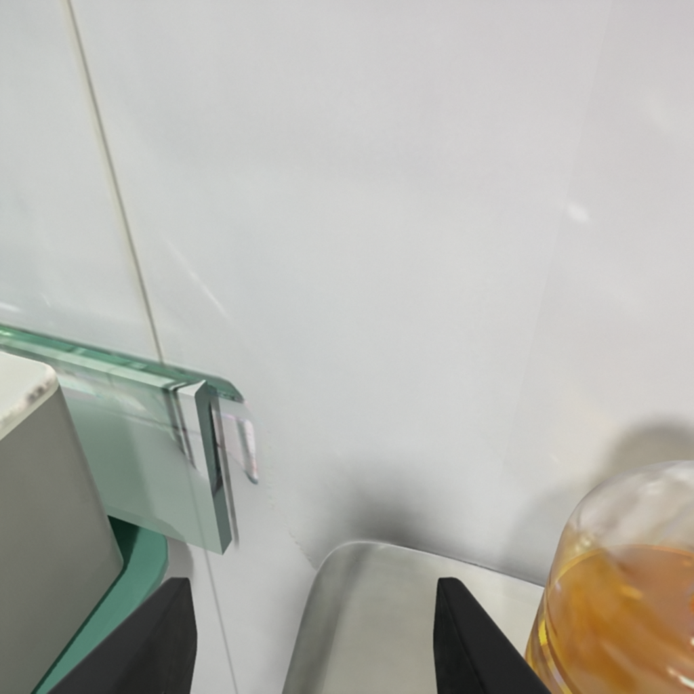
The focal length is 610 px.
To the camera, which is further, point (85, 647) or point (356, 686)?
point (85, 647)

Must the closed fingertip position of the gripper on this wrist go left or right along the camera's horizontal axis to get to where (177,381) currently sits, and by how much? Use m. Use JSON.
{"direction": "left", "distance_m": 0.068}

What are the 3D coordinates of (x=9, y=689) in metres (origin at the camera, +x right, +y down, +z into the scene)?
(-0.141, 0.143, 0.254)

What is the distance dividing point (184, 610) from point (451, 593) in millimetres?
38

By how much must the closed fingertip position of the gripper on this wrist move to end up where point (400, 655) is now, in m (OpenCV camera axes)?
(0.026, 0.079, 0.141)

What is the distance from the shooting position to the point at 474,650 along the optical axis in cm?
6.9

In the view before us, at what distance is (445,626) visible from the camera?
8.2 cm

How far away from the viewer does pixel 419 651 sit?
9.26 inches

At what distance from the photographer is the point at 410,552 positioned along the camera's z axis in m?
0.273

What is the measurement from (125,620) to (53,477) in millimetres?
201

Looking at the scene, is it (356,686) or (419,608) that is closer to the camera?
(356,686)

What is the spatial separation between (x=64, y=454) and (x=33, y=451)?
0.059ft

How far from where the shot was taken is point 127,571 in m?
0.322

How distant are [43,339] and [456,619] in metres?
0.266

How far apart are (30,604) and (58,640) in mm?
35

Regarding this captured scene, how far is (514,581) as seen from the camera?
0.859 feet

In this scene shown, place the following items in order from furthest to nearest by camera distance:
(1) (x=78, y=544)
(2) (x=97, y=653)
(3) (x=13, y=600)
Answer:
(1) (x=78, y=544) → (3) (x=13, y=600) → (2) (x=97, y=653)

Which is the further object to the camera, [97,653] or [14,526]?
[14,526]

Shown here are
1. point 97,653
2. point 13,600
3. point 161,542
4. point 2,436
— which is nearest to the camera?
point 97,653

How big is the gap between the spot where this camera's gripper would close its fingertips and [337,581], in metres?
0.177

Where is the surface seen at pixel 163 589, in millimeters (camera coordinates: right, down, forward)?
(-25, 34, 84)

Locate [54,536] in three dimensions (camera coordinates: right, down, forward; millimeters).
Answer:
(-125, 81, 261)

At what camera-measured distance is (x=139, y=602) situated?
30.9 centimetres

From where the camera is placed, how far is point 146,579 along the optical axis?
0.319m

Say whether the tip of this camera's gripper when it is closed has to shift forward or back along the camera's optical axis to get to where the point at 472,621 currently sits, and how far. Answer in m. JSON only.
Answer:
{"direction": "back", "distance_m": 0.017}

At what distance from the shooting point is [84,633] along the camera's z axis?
295mm
